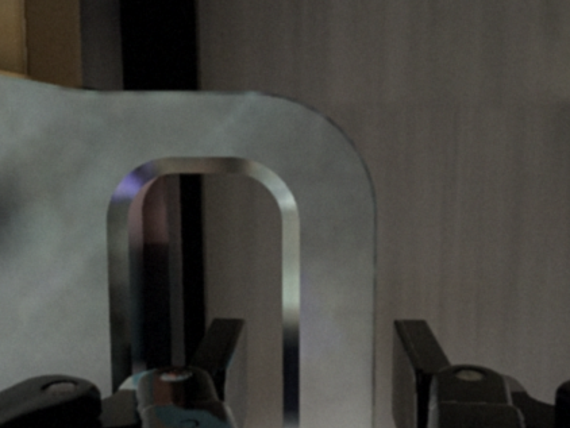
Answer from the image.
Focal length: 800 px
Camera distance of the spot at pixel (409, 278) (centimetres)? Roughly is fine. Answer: 92 cm.
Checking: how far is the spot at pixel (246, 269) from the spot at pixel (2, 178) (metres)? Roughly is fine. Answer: 0.78 m.
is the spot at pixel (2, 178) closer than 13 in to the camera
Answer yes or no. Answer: Yes.
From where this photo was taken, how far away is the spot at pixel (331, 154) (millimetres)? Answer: 147 mm.
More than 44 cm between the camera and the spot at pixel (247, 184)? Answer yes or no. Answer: Yes.
